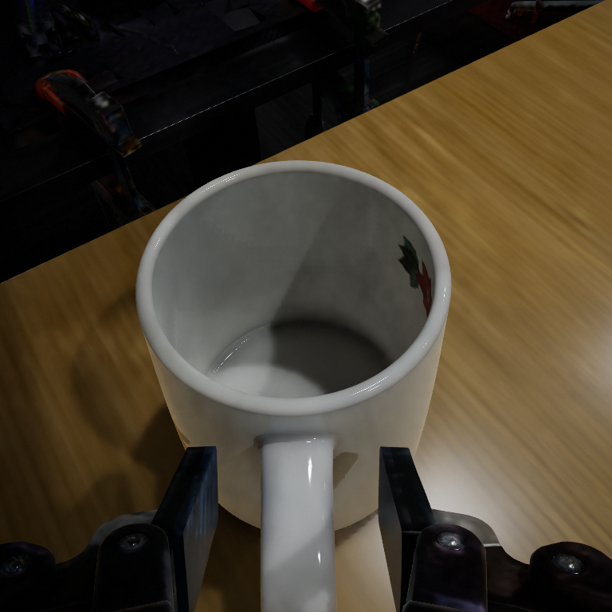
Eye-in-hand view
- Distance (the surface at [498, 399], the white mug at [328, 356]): 8cm
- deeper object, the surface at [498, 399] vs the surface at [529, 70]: The surface at [529, 70]
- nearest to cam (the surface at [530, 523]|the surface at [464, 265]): The surface at [530, 523]
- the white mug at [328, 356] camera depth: 26cm
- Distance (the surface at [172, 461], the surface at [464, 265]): 17cm
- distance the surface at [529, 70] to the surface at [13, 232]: 129cm
